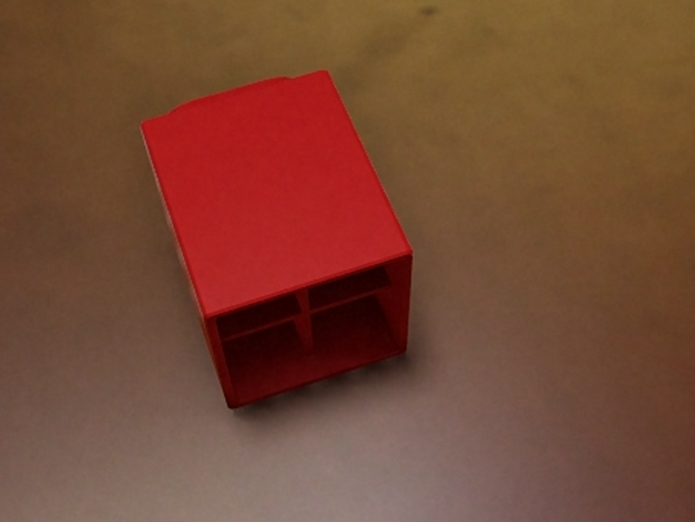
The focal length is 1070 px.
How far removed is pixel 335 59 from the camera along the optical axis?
0.217 meters

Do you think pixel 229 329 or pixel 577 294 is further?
pixel 577 294

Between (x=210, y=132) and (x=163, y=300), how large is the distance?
3.6 centimetres

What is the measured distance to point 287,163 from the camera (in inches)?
6.40

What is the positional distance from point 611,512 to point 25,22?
0.499ft

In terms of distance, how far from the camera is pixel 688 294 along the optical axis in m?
0.186

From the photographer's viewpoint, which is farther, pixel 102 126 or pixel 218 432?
pixel 102 126

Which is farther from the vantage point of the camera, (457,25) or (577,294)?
(457,25)

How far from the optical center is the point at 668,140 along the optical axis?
20.4cm

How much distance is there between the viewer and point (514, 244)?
0.629ft

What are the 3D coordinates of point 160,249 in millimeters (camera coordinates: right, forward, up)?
(-34, 193, 2)

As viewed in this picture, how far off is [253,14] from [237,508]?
0.107 meters

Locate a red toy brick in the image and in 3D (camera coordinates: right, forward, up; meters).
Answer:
(318, 252), at (-0.004, 0.154, 0.001)

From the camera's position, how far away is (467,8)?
22.3 centimetres

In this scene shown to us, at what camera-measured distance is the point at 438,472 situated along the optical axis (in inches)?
6.65

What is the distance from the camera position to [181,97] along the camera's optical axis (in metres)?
0.212

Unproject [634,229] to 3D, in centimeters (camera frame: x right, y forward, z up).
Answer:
(5.2, 19.3, 0.6)
